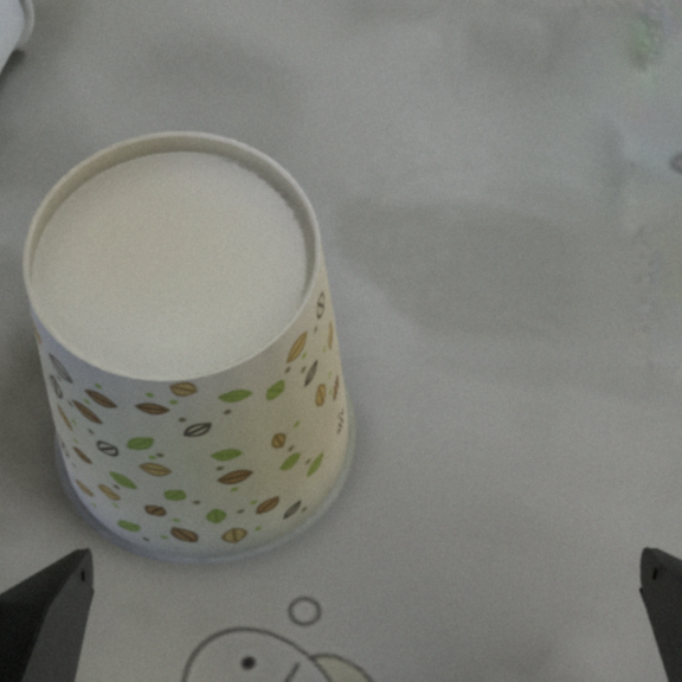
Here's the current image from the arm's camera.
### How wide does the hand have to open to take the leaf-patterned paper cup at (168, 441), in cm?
The real width of the leaf-patterned paper cup at (168, 441) is roughly 5.5 centimeters.

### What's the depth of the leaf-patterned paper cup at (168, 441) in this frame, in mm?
The leaf-patterned paper cup at (168, 441) lies at roughly 265 millimeters from the camera.

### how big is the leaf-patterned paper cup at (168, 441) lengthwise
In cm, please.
Lengthwise, the leaf-patterned paper cup at (168, 441) comes in at around 9.1 centimeters.

